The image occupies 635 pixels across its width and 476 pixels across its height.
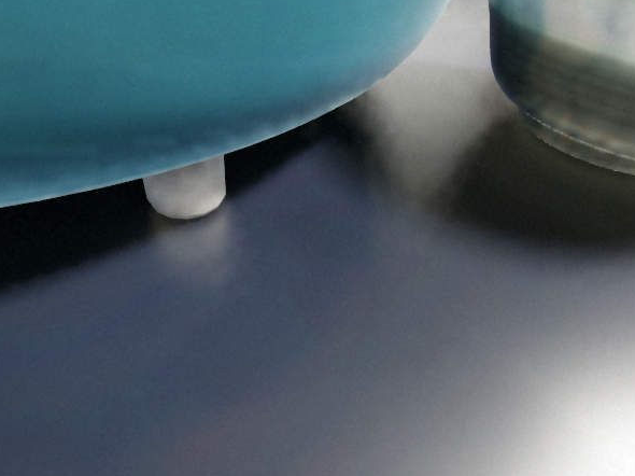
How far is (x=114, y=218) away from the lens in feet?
0.25

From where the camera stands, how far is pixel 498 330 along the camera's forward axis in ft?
0.22

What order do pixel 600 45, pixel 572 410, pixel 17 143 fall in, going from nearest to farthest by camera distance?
1. pixel 17 143
2. pixel 572 410
3. pixel 600 45

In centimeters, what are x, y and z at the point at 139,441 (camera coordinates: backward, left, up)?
(-4.9, 2.2, -2.5)

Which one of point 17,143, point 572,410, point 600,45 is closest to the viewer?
point 17,143

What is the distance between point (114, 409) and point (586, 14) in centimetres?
10.7

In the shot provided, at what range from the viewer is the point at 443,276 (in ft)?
0.24

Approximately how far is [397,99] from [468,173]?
0.04m

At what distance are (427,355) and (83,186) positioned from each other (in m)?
0.06

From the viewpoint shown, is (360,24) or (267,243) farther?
(267,243)

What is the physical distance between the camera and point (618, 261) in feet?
0.27

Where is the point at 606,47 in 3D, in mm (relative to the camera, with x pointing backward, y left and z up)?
(-79, -58, 38)

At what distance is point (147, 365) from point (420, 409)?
0.04 meters

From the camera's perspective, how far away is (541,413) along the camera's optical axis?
58mm

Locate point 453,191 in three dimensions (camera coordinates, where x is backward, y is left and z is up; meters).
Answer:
(-0.095, -0.032, 0.011)

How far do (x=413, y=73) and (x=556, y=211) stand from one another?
82mm

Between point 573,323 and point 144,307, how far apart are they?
7.1cm

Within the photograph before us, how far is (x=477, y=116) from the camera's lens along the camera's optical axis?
0.416 ft

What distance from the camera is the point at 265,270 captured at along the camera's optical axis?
0.07 metres

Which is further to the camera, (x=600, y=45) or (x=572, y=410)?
(x=600, y=45)

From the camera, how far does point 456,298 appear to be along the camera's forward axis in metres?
0.07

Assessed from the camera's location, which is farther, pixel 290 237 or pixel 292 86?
pixel 290 237

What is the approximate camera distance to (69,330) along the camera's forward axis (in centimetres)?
5.9
